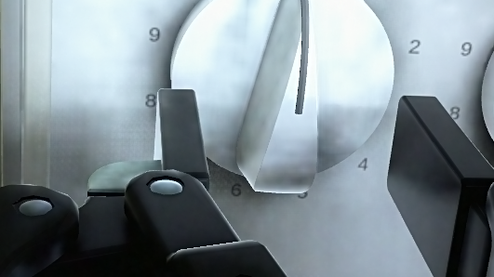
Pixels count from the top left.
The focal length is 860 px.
**Estimate the left/right move needed to align the gripper with the surface at (467,99). Report lengths in centimetres.**
4.7 cm right

**Quick one: depth of the surface at (467,99) (centimetres)?**
20.3 cm

